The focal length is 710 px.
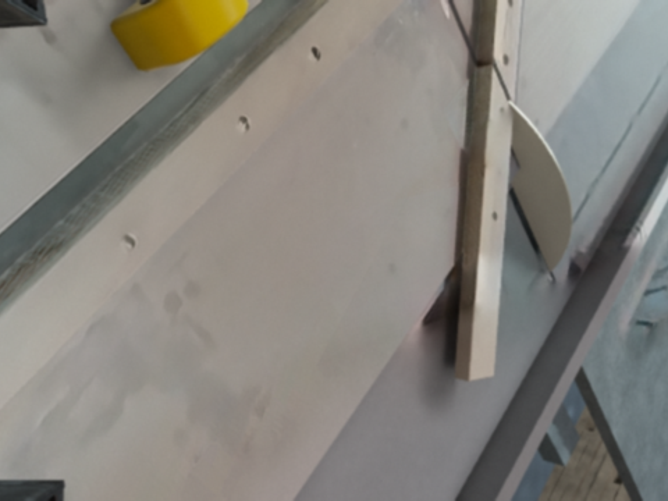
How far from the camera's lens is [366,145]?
54.0 centimetres

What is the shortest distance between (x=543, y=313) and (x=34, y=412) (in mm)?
557

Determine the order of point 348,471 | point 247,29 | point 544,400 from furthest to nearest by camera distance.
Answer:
point 544,400 > point 348,471 > point 247,29

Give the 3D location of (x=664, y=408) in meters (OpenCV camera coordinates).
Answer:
(0.598, 0.286, 1.310)

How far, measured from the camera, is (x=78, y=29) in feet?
1.182

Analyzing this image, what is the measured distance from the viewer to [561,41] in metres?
0.725

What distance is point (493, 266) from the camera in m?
0.642

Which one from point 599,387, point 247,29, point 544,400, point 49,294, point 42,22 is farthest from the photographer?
point 599,387

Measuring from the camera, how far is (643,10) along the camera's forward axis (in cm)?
88.9

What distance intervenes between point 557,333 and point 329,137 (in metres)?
0.403

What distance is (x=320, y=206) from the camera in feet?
1.677

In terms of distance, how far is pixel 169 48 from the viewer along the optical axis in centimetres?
35.2

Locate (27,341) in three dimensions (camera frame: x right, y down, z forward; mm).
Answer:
(-148, 44, 334)

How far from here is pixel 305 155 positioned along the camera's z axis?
1.632 feet

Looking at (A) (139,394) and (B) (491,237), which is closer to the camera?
(A) (139,394)

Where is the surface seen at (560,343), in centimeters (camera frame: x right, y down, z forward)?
(24.2, 9.9, 76.9)

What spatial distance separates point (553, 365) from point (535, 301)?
0.226 ft

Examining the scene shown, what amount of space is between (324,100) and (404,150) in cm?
9.3

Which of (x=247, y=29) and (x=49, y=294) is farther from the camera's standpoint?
(x=247, y=29)

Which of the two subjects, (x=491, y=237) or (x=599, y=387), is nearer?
(x=491, y=237)

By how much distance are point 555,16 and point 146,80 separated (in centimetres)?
48.0

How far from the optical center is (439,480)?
2.181 feet

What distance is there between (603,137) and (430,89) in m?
0.344
